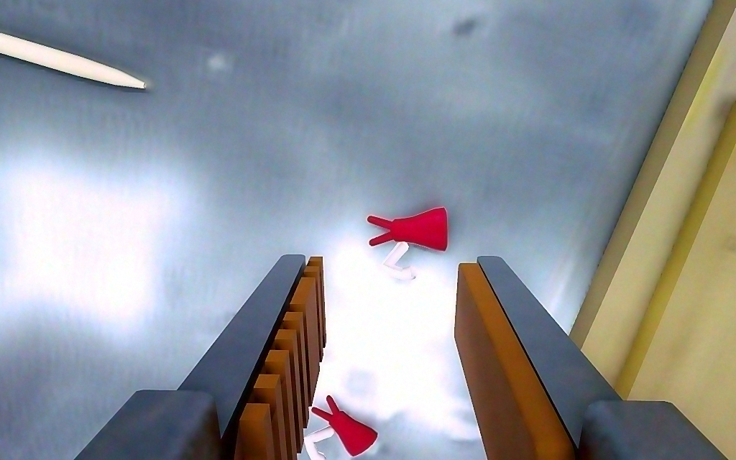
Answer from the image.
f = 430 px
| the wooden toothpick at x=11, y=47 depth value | 2.9 inches |
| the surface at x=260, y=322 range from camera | 2.0 inches |
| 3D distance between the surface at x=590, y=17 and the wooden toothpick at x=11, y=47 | 3.9 inches |
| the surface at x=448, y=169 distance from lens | 3.2 inches |
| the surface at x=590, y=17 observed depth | 2.8 inches |
